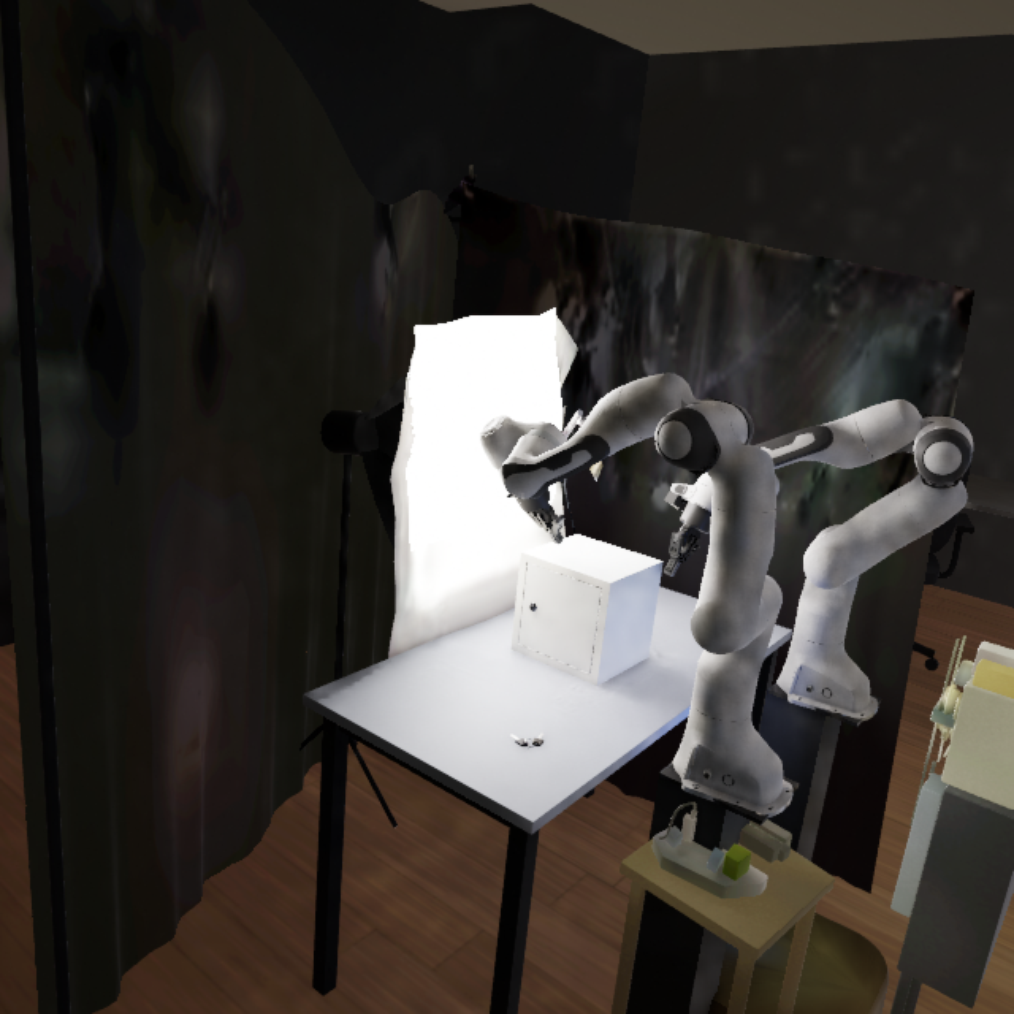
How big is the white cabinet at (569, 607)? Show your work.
Real size ≈ 33.2 cm
Edges: (516, 599), (653, 620)
Apparent size = √((653 − 516)² + (620 − 599)²) = 139 px
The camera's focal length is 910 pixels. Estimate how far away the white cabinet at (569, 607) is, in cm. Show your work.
Depth = focal length × real size ÷ apparent size = 910 × 33.2 ÷ 139 = 217.4 cm
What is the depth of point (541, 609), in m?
2.094
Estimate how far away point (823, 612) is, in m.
2.006
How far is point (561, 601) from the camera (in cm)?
205.3
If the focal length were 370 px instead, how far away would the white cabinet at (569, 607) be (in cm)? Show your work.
Depth = focal length × real size ÷ apparent size = 370 × 33.2 ÷ 139 = 88.4 cm
